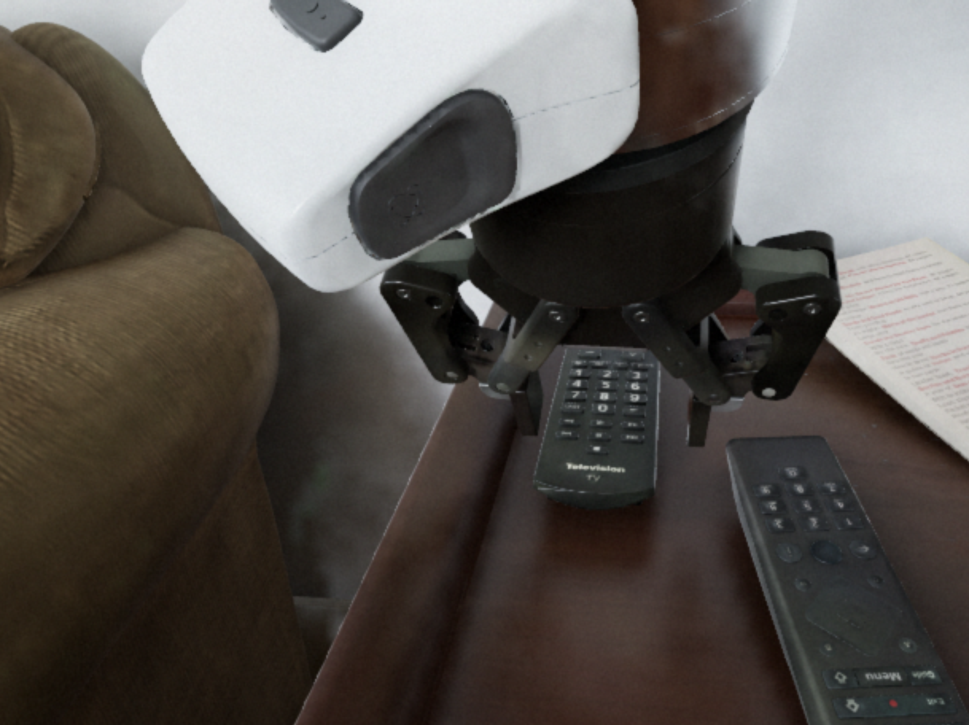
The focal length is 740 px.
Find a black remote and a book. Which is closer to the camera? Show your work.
Black remote: pixel (608, 390), depth: about 36.2 cm
Book: pixel (925, 342), depth: about 40.6 cm
Compare the depths: 36.2 < 40.6
Closer to the camera: black remote
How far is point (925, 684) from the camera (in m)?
0.23
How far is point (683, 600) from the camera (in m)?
0.28
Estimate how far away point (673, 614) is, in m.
0.27
